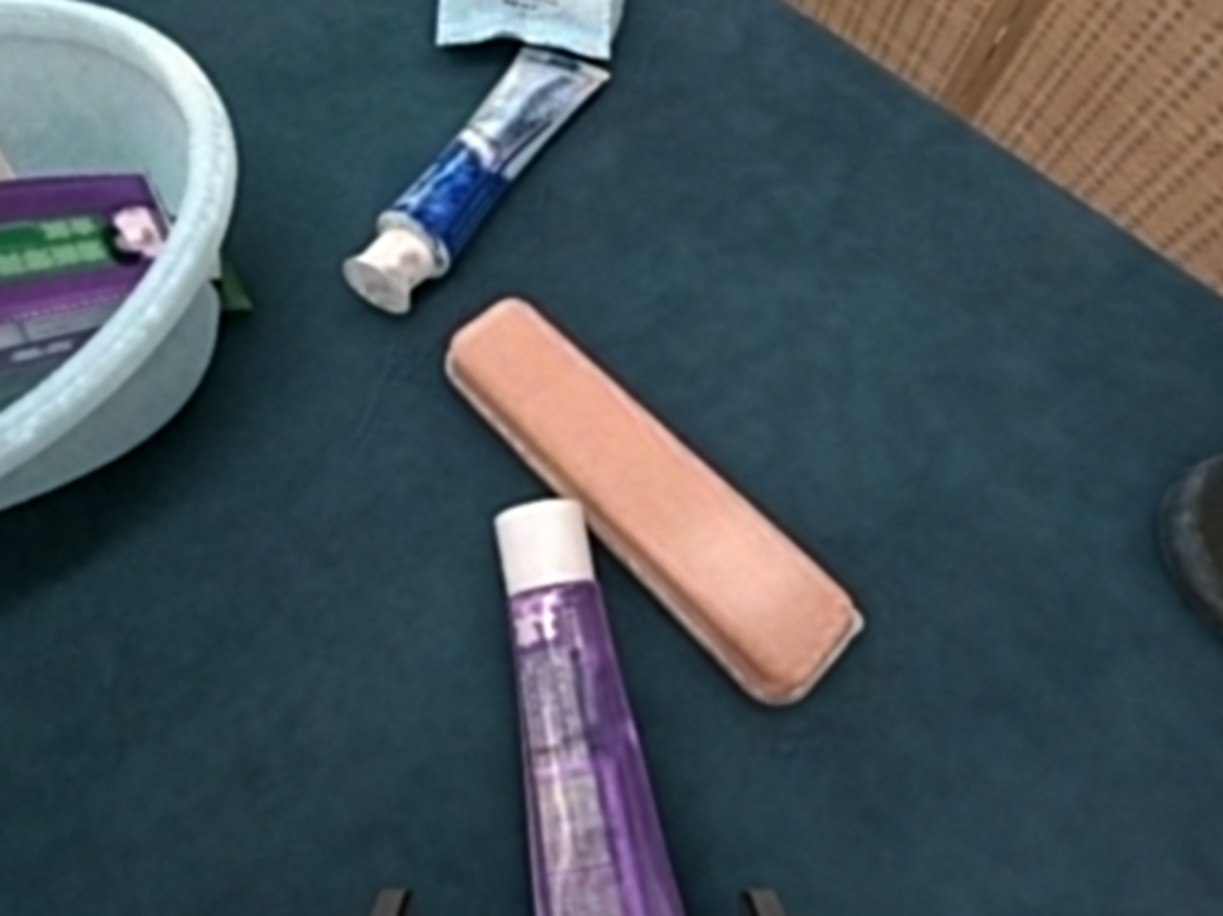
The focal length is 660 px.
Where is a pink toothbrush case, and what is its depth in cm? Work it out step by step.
Pixel: (793, 624)
Opposite edges: (478, 318), (823, 663)
Span in pixels = √((823 - 478)² + (663 - 318)²) = 488 px
Actual span ≈ 18.8 cm
Depth = focal length · actual span / span in pixels = 660 · 18.8 / 488 = 25.4 cm
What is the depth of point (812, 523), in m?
0.273
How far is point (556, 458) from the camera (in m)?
0.262
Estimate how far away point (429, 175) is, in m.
0.318
